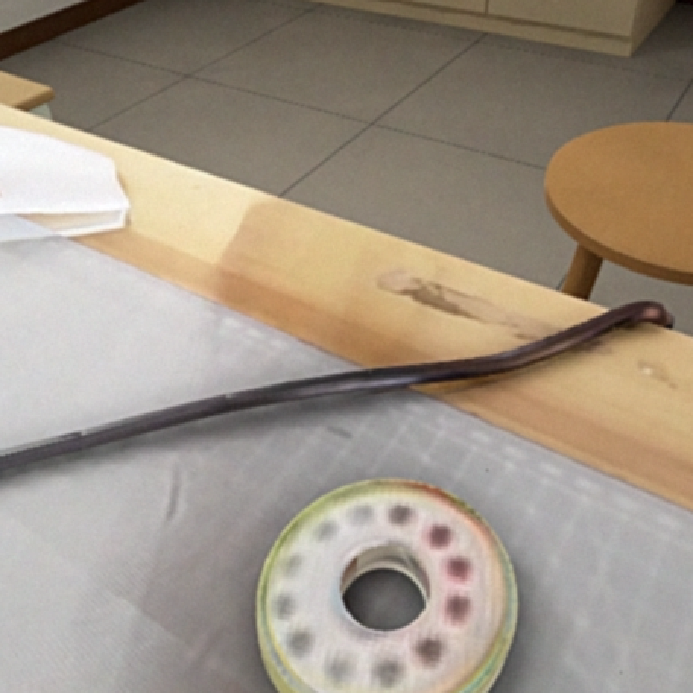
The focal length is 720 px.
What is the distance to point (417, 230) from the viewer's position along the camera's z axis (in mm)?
1526

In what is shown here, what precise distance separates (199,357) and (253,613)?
8.6cm

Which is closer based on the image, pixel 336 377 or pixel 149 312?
pixel 336 377

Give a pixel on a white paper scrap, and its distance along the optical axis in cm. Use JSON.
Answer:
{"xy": [46, 184], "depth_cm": 30.3}

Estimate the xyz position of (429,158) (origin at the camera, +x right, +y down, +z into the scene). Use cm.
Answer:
(20.4, -46.5, 173.6)

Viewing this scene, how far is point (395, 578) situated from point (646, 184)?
754 millimetres

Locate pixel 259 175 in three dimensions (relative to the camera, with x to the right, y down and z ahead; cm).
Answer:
(-21.2, -41.8, 171.6)

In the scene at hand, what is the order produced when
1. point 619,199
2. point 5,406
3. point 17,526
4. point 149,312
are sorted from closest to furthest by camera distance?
1. point 17,526
2. point 5,406
3. point 149,312
4. point 619,199

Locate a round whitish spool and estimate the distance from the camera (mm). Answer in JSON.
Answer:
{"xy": [392, 672], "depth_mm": 149}

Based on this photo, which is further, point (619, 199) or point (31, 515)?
point (619, 199)

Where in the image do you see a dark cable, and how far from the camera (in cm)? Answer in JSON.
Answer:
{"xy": [575, 336], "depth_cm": 22.4}

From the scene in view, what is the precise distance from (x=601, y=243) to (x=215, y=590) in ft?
2.17

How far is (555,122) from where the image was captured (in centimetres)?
183.9

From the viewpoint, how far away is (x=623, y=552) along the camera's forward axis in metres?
0.18

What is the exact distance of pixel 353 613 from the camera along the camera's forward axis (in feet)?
0.56

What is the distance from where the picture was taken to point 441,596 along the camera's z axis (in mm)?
159

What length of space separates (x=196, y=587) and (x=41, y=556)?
0.04 m

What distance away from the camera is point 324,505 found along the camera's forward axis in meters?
0.18

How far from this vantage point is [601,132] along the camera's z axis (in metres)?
0.90

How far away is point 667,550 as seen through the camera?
177 millimetres
